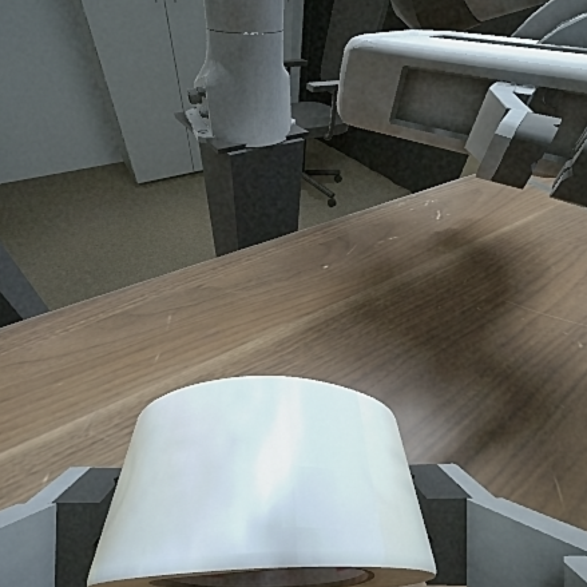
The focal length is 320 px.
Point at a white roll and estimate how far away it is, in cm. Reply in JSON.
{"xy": [281, 451], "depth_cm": 5.2}
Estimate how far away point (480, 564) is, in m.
0.06
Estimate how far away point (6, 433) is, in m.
0.19
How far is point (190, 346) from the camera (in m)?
0.24
